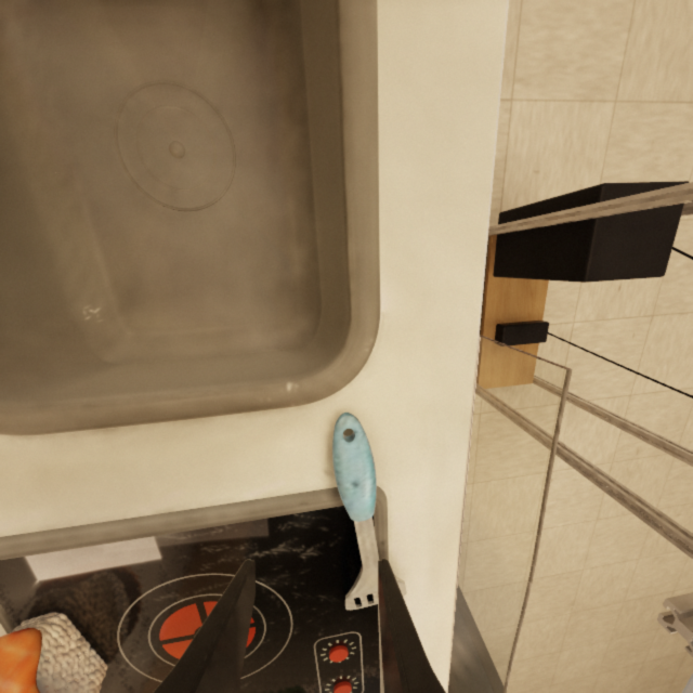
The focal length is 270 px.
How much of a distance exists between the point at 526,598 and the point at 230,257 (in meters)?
0.22

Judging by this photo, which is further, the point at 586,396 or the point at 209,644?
the point at 586,396

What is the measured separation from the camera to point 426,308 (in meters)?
0.12

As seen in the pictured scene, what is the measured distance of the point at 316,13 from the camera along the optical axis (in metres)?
0.10

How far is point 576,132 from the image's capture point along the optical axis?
0.75 meters

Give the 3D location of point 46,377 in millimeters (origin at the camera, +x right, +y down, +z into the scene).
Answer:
(-141, 14, 128)

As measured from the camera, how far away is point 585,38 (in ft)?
2.26

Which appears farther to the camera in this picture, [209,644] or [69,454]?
[69,454]

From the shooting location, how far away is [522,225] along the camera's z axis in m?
0.59

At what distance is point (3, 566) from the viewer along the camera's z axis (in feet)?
0.41

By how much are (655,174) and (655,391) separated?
2.524 feet

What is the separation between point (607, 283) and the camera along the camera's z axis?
2.925ft

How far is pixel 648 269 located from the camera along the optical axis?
19.74 inches

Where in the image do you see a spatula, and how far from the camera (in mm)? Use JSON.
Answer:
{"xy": [361, 461], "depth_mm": 125}

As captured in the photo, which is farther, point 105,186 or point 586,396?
point 586,396

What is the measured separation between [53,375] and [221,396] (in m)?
0.09

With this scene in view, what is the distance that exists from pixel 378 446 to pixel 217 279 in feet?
0.44

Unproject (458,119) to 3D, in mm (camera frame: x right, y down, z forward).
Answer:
(42, -84, 101)
